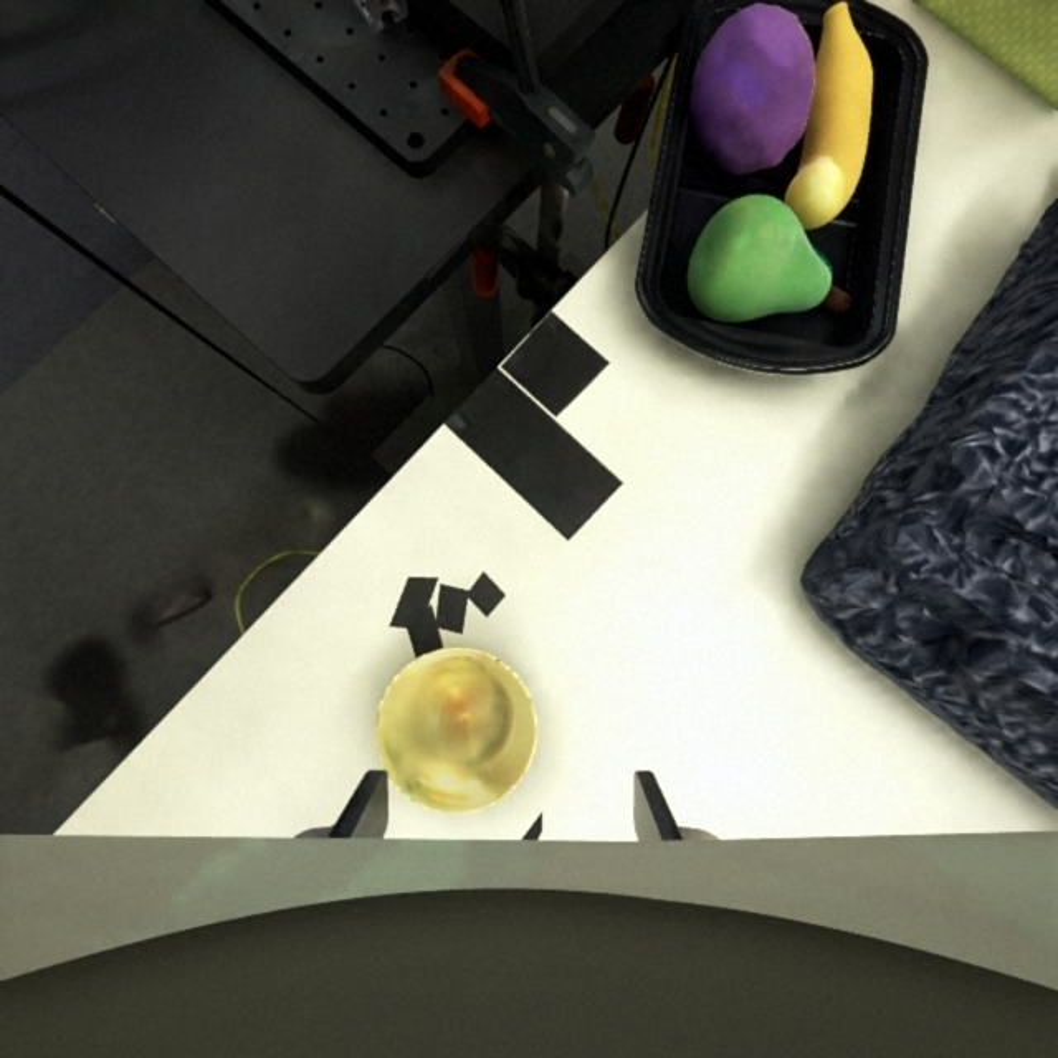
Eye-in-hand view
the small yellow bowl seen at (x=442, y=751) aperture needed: 3.2 in.
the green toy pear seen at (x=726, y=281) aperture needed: 2.8 in.
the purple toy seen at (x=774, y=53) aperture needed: 2.7 in.
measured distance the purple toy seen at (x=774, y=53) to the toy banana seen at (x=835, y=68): 2.3 in.
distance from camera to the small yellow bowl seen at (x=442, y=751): 10.6 in.
